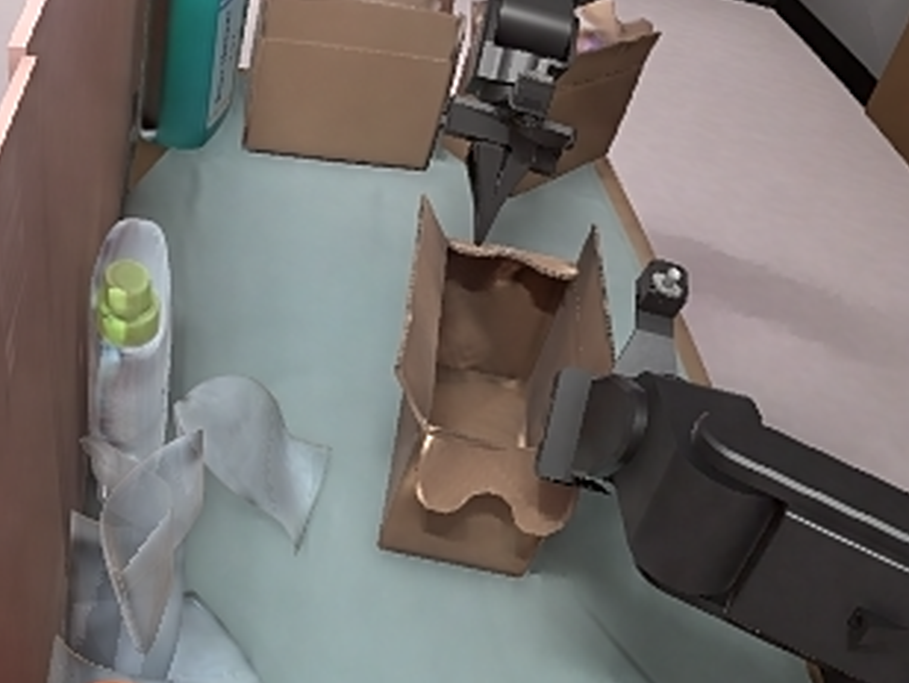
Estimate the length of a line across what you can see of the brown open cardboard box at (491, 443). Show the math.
Physical size ≈ 25.6 cm
Edges: (473, 567), (521, 250)
Size in the image = sqrt((521 - 473)^2 + (567 - 250)^2) = 321 px
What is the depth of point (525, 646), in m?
0.637
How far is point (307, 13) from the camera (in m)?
0.965
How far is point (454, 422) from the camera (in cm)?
78.9
